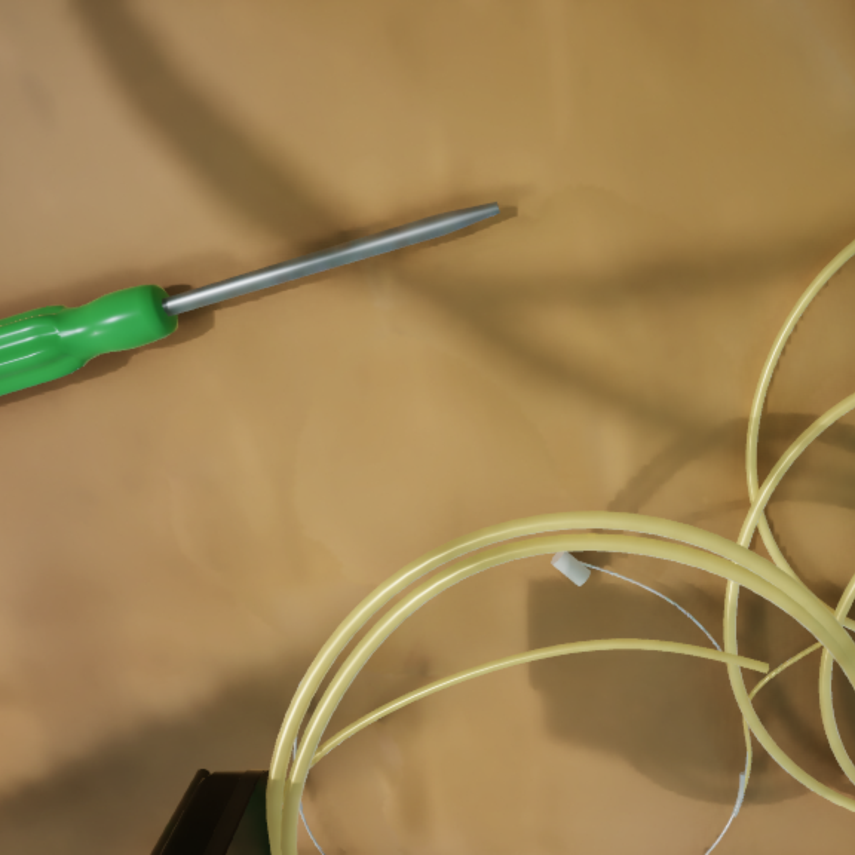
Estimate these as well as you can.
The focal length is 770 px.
Advance the TCP 9 centimetres along its approach direction: would it remain short of the yellow string coils seen at (x=823, y=422)?
no
how far left-right is the yellow string coils seen at (x=823, y=422) relative to the hand
Roughly is fine. Write numbers in words.
four centimetres right
Is it an upward or downward move in the gripper's image to point at the yellow string coils seen at (x=823, y=422)?
up
